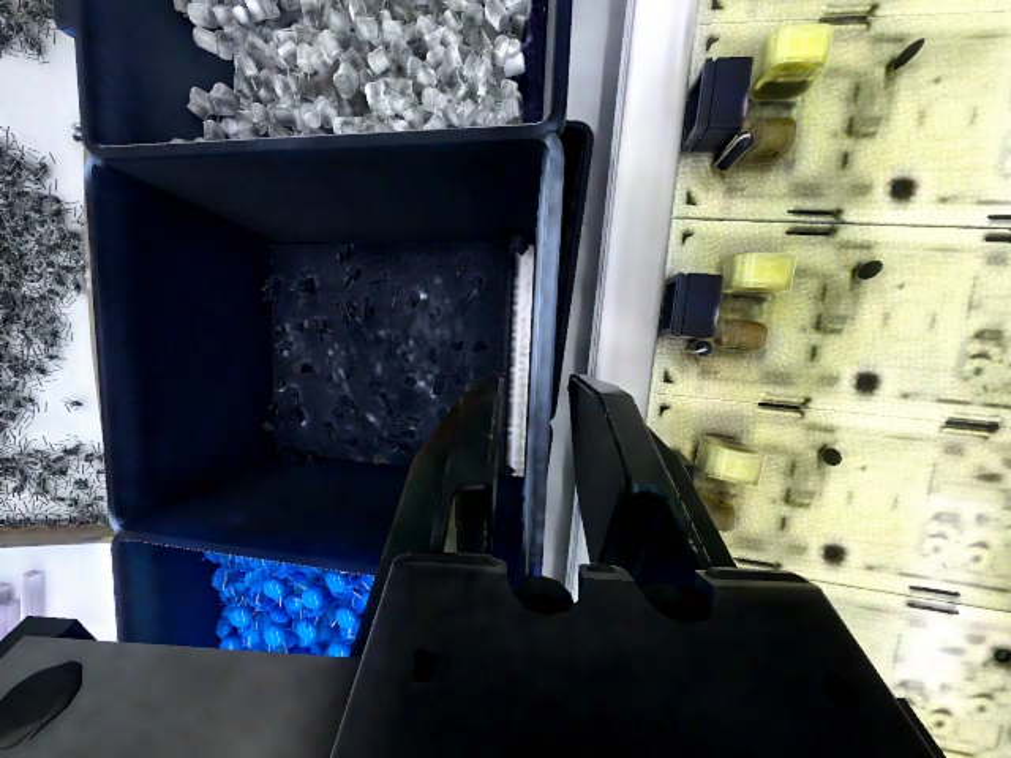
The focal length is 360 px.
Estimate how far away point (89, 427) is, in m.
0.24
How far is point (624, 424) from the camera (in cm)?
6.9
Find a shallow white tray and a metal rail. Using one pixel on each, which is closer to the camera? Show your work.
Shallow white tray: at (29, 101), depth ≈ 22.0 cm
Metal rail: at (643, 48), depth ≈ 12.8 cm
Compare the depths: 12.8 < 22.0
Answer: metal rail
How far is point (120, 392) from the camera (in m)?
0.11
